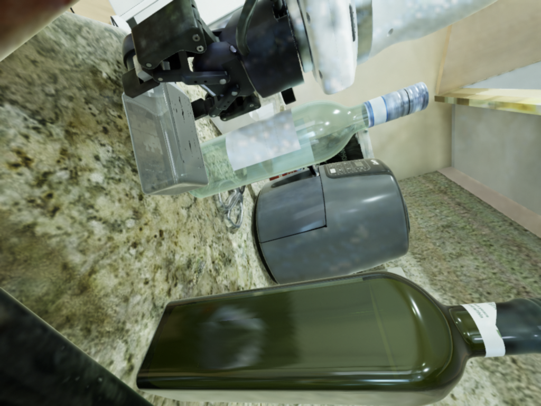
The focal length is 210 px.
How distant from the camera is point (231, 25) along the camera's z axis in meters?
0.18

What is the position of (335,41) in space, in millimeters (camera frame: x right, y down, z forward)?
(40, -99, 130)

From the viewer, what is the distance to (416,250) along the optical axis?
549 millimetres

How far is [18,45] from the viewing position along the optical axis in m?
0.12

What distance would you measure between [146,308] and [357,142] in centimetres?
67.0

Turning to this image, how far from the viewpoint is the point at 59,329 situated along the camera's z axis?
13.9 cm

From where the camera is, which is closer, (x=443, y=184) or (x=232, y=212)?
(x=232, y=212)

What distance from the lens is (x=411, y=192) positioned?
76.2cm

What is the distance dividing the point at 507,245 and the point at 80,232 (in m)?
0.75

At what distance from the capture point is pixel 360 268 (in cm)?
47.1

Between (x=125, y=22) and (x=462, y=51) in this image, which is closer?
(x=462, y=51)

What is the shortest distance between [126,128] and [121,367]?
22.2cm

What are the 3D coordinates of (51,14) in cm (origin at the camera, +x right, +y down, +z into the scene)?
(-11.0, -9.5, 10.7)

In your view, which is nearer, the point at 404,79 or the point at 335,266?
the point at 335,266

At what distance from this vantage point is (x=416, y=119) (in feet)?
2.46

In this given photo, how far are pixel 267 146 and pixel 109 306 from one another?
0.690 feet

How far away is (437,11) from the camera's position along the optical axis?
15.5cm
